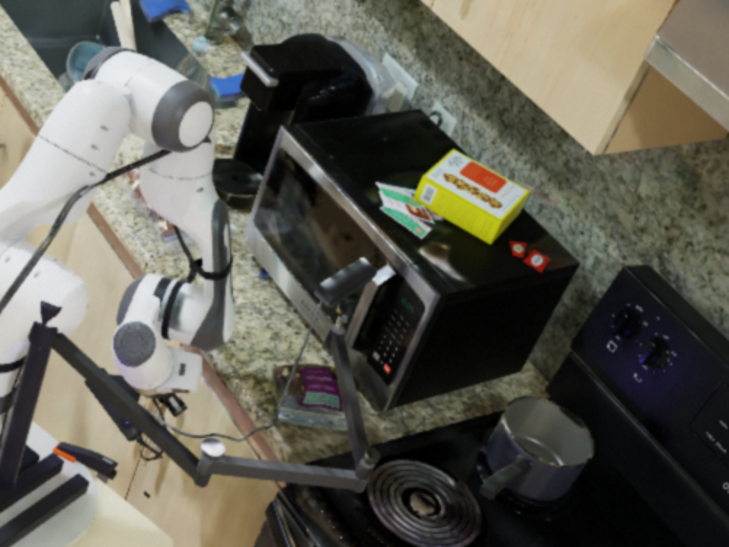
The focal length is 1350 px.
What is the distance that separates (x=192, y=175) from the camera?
2016mm

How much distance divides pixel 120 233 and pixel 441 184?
2.042ft

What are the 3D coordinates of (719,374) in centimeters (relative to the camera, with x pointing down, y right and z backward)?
(15.6, 54.5, -214.6)

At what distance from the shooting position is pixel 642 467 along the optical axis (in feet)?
7.461

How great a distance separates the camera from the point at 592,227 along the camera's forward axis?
2.416 meters

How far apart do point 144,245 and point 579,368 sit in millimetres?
805

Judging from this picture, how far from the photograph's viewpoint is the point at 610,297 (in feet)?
7.492

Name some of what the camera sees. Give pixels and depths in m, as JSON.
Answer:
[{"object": "black stove control panel", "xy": [629, 374], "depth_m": 2.261}]

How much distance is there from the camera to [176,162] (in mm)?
1997

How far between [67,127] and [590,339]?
0.980m

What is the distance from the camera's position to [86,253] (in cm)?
265.8

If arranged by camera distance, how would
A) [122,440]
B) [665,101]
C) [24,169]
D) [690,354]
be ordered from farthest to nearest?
[122,440]
[690,354]
[665,101]
[24,169]

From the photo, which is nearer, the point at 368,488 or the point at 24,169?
the point at 24,169

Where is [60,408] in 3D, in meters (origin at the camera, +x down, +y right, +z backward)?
(0.288, -0.649, -2.837)

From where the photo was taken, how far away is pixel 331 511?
200.7cm

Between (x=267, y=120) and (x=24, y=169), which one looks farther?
(x=267, y=120)

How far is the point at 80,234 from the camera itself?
8.747 feet

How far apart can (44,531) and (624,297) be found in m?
1.007
